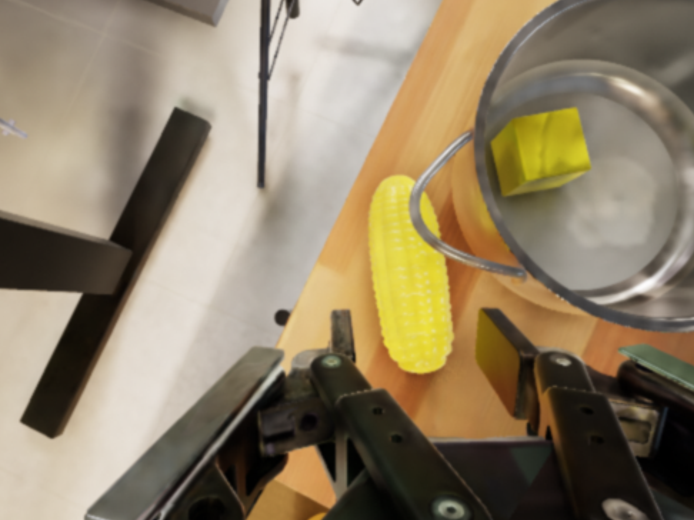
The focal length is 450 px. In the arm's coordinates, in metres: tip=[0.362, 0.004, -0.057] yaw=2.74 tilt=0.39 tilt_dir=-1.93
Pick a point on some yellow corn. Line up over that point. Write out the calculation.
Yellow corn: pixel (414, 297)
Going straight down, the gripper lands at: (401, 325)
Offset right in the picture ~ 0.006 m
Offset up in the picture ~ 0.012 m
Picture right, in the arm's axes = (cos(yaw), sin(yaw)) = (cos(2.74), sin(2.74)) = (-0.920, 0.391)
Picture up, in the arm's axes = (-sin(yaw), cos(yaw)) = (-0.391, -0.920)
Move = offset right * picture right + offset up * picture up = 0.006 * (-0.920, 0.391) + 0.012 * (-0.391, -0.920) = (-0.010, -0.009) m
Goal = tip + move = (0.362, 0.004) + (-0.010, -0.009) = (0.352, -0.005) m
Length of the move = sqrt((-0.010)**2 + (-0.009)**2) = 0.013 m
Lined up before moving (within 0.02 m)? 0.013 < 0.02, so yes
